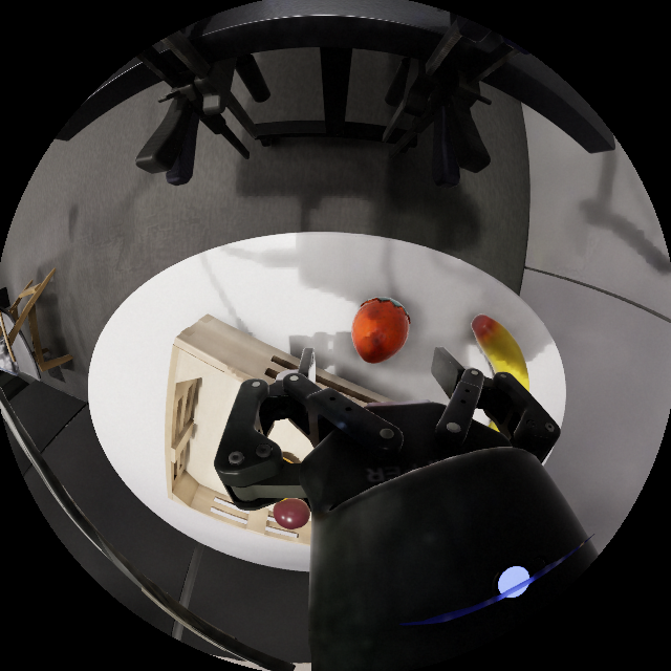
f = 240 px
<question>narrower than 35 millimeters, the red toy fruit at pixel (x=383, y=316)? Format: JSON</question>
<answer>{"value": false}</answer>
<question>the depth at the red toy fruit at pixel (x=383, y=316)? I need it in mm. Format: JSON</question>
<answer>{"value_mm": 156}</answer>
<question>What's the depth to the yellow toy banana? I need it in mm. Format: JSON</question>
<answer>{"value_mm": 173}</answer>
